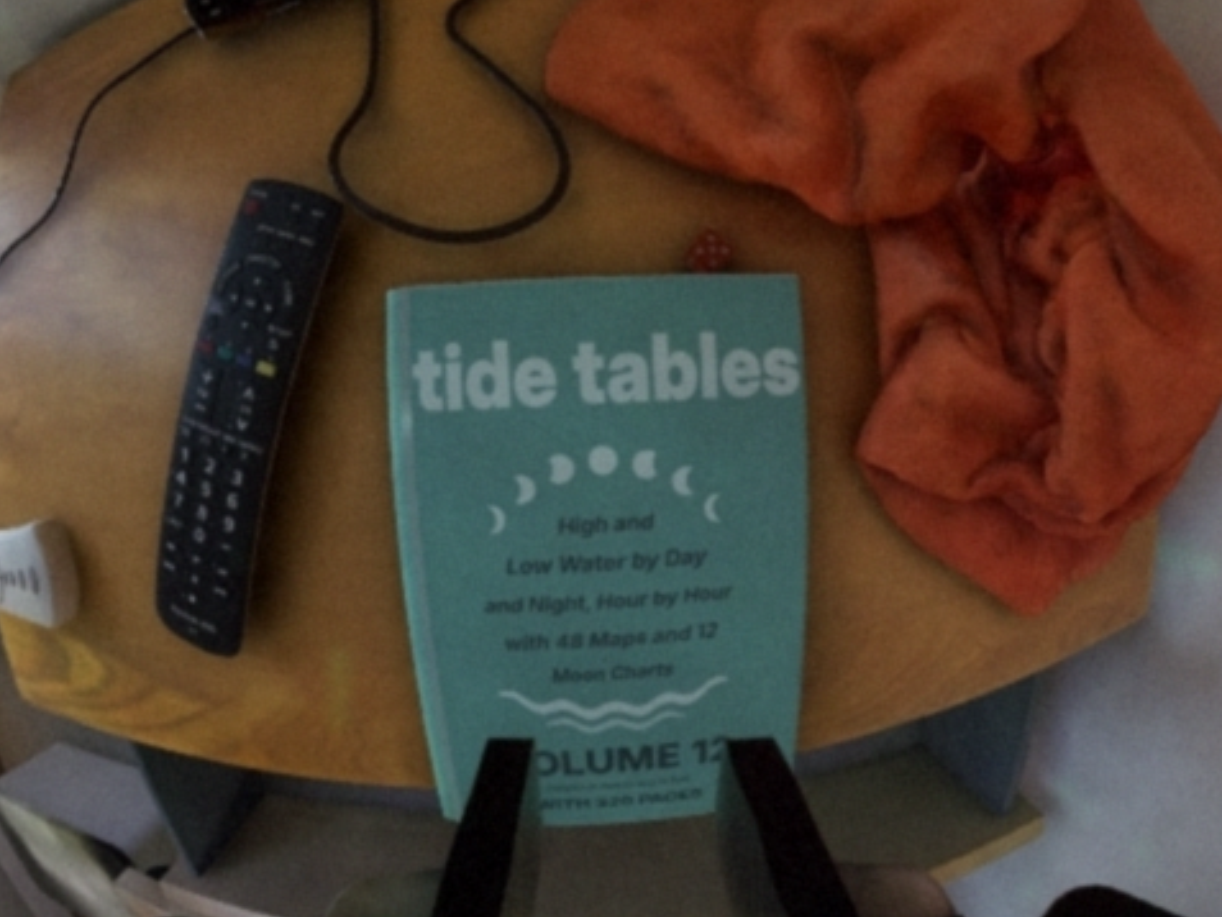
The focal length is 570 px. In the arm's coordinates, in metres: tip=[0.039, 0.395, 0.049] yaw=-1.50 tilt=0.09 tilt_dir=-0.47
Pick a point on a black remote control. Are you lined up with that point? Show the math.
Black remote control: at (267, 341)
Spot straight below the gripper: (598, 554)
Gap right in the image ≈ -0.133 m
Gap up in the image ≈ 0.081 m
Image right, in the arm's axes = (cos(yaw), sin(yaw)) = (cos(-1.50), sin(-1.50)) = (0.071, -0.997)
Image up, in the arm's axes = (-sin(yaw), cos(yaw)) = (0.997, 0.071)
Move = gap right × image right + gap up × image up = -0.133 × (0.071, -0.997) + 0.081 × (0.997, 0.071) = (0.071, 0.138) m
Target = tip + move = (0.039, 0.395) + (0.071, 0.138) = (0.110, 0.533) m
Distance to move = √(0.071² + 0.138²) = 0.155 m
Lined up (within 0.02 m)? 0.155 ≥ 0.02, so no
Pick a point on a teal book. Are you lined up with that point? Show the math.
Teal book: at (554, 495)
Spot straight below the gripper: (598, 554)
Gap right in the image ≈ -0.015 m
Gap up in the image ≈ 0.022 m
Image right, in the arm's axes = (cos(yaw), sin(yaw)) = (cos(-1.50), sin(-1.50)) = (0.071, -0.997)
Image up, in the arm's axes = (-sin(yaw), cos(yaw)) = (0.997, 0.071)
Move = gap right × image right + gap up × image up = -0.015 × (0.071, -0.997) + 0.022 × (0.997, 0.071) = (0.021, 0.017) m
Target = tip + move = (0.039, 0.395) + (0.021, 0.017) = (0.060, 0.412) m
Distance to move = √(0.021² + 0.017²) = 0.027 m
Lined up (within 0.02 m)? 0.027 ≥ 0.02, so no
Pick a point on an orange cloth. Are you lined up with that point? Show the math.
Orange cloth: at (862, 14)
Spot straight below the gripper: (598, 554)
Gap right in the image ≈ 0.090 m
Gap up in the image ≈ 0.190 m
Image right, in the arm's axes = (cos(yaw), sin(yaw)) = (cos(-1.50), sin(-1.50)) = (0.071, -0.997)
Image up, in the arm's axes = (-sin(yaw), cos(yaw)) = (0.997, 0.071)
Move = gap right × image right + gap up × image up = 0.090 × (0.071, -0.997) + 0.190 × (0.997, 0.071) = (0.196, -0.076) m
Target = tip + move = (0.039, 0.395) + (0.196, -0.076) = (0.235, 0.319) m
Distance to move = √(0.196² + (-0.076)²) = 0.210 m
Lined up (within 0.02 m)? 0.210 ≥ 0.02, so no
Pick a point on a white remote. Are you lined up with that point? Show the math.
White remote: at (26, 575)
Spot straight below the gripper: (598, 554)
Gap right in the image ≈ -0.315 m
Gap up in the image ≈ -0.040 m
Image right, in the arm's axes = (cos(yaw), sin(yaw)) = (cos(-1.50), sin(-1.50)) = (0.071, -0.997)
Image up, in the arm's axes = (-sin(yaw), cos(yaw)) = (0.997, 0.071)
Move = gap right × image right + gap up × image up = -0.315 × (0.071, -0.997) + (-0.040) × (0.997, 0.071) = (-0.062, 0.311) m
Target = tip + move = (0.039, 0.395) + (-0.062, 0.311) = (-0.023, 0.706) m
Distance to move = √((-0.062)² + 0.311²) = 0.317 m
Lined up (within 0.02 m)? 0.317 ≥ 0.02, so no
